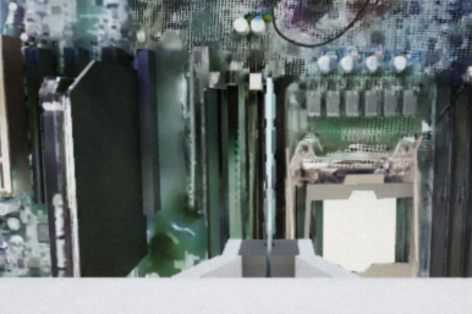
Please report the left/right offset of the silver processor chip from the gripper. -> 46 millimetres to the right
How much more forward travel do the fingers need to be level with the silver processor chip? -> 64 millimetres
